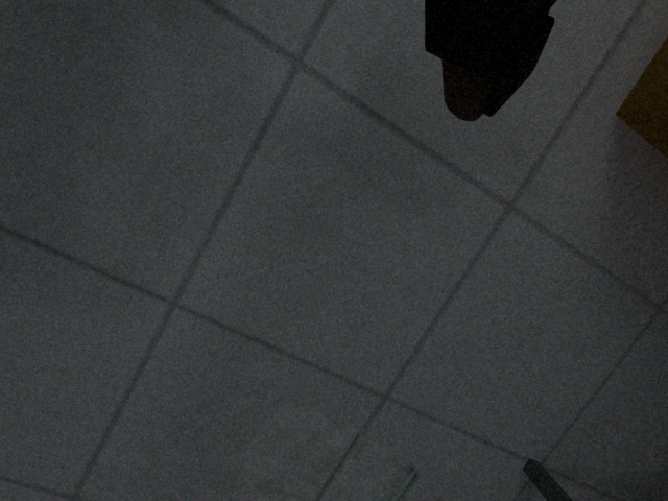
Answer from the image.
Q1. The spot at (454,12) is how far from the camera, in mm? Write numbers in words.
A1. seventy-five millimetres

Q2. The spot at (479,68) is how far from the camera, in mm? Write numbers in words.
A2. seventy-nine millimetres

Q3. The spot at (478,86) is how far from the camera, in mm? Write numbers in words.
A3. ninety-two millimetres

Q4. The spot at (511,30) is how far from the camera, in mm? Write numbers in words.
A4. seventy-three millimetres

